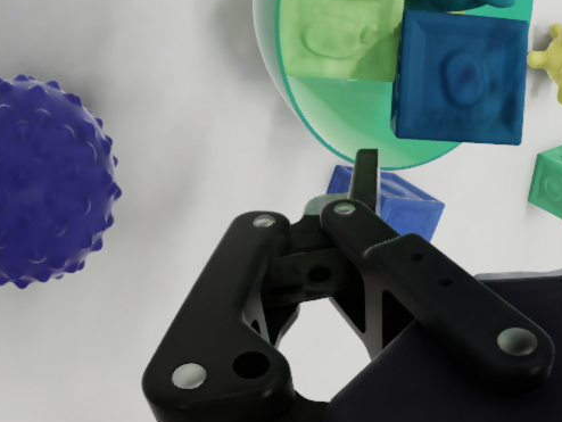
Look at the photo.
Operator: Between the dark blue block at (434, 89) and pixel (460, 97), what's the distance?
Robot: about 1.1 cm
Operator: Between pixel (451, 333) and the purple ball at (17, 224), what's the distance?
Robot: about 14.6 cm
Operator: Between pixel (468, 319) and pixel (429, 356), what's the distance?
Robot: about 0.9 cm
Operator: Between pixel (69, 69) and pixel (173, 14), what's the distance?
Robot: about 5.8 cm
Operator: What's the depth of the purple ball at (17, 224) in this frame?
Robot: about 15.8 cm
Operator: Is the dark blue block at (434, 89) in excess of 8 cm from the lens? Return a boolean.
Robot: true
